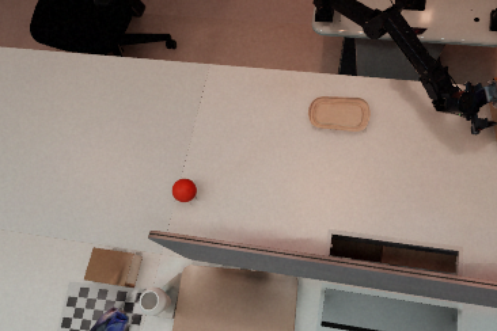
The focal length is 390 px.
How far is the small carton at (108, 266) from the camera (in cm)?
110.9
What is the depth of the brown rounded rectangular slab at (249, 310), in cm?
113.8
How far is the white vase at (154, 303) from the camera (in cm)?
109.8
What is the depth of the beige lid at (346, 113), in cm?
130.2
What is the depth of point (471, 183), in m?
1.19
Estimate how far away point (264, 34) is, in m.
2.36
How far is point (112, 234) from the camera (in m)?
1.25
